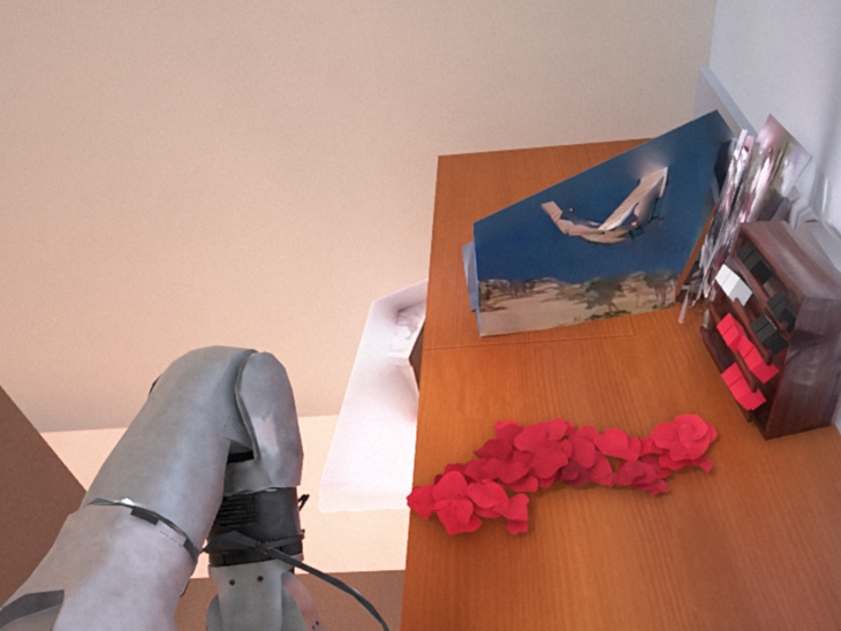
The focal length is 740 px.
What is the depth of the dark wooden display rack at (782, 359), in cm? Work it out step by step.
Physical size ≈ 21.3 cm
Edges: (753, 420), (809, 242)
Size in pixels = √((809 - 753)² + (420 - 242)²) = 187 px
Distance from the camera = focal length × physical size / size in pixels = 740 × 21.3 / 187 = 84.3 cm
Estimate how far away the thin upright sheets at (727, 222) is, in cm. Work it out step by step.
Physical size ≈ 27.1 cm
Edges: (677, 302), (785, 130)
Size in pixels = √((785 - 677)² + (302 - 130)²) = 203 px
Distance from the camera = focal length × physical size / size in pixels = 740 × 27.1 / 203 = 98.8 cm
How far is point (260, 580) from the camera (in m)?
0.449
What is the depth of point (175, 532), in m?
0.371
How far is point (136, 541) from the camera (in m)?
0.352
